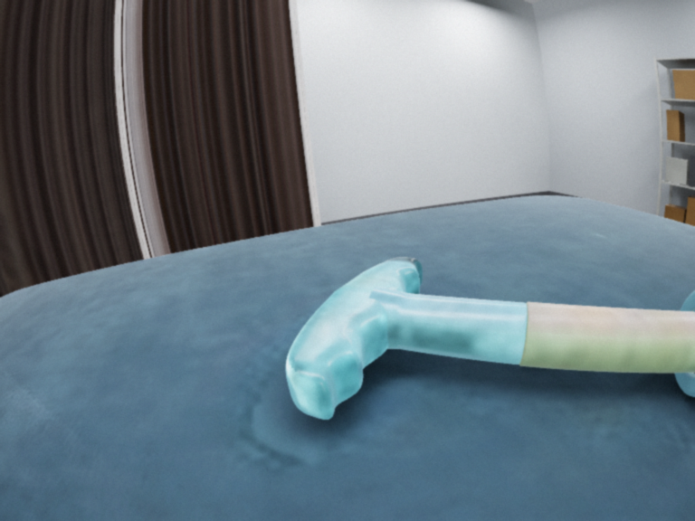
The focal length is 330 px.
Depth to the point at 177,35, please. Reply in plain English. 67.7cm from the camera.
Depth to the point at 166,46, please. Reply in plain English. 67.3cm from the camera.
Depth to the point at 516,336, please. Reply in plain English. 7.0cm from the camera.
Depth to the point at 236,9, please. Reply in plain English. 71.6cm from the camera.
Depth to the point at 36,99, please. Reply in plain English. 34.3cm from the camera.
Depth to the point at 352,309, please. Reply in plain English. 8.4cm from the camera.
What's the distance to the point at 125,197 from the camera position? Reply in plain English. I'd say 72.4cm.
Could you work out the distance between the point at 166,46 and the point at 236,9? Reply in plain English. Roughly 23.1cm in a straight line.
